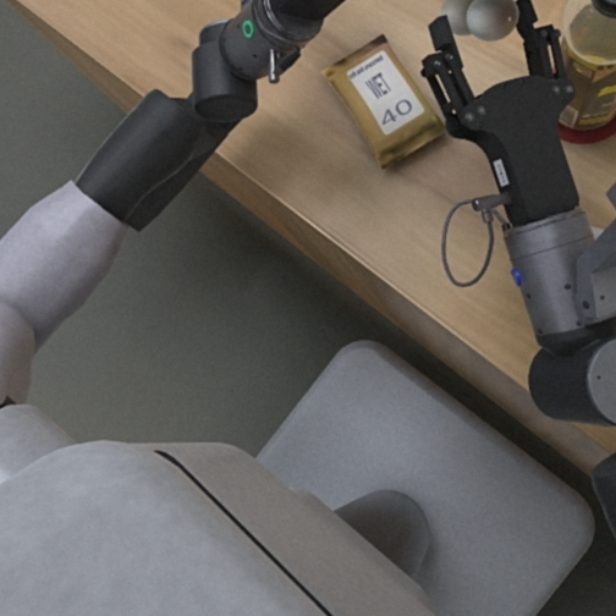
What's the z-distance of the wet wipes packet at (400, 99) from the camera?
Answer: 870 mm.
How far is the spot at pixel (69, 289) from where the picture was taken?
Answer: 743 mm.
How far away does the spot at pixel (428, 601) sit from the point where this was shot?
Answer: 681 mm.
Checking: how far is the spot at pixel (391, 391) from my camera right now?
Answer: 1379 mm.
Measure the wet wipes packet at (400, 99) to the spot at pixel (423, 436), straight line.
Answer: 648 mm.
Does the spot at pixel (188, 611) or the spot at pixel (423, 436) sit farther from the camera?
Answer: The spot at pixel (423, 436).
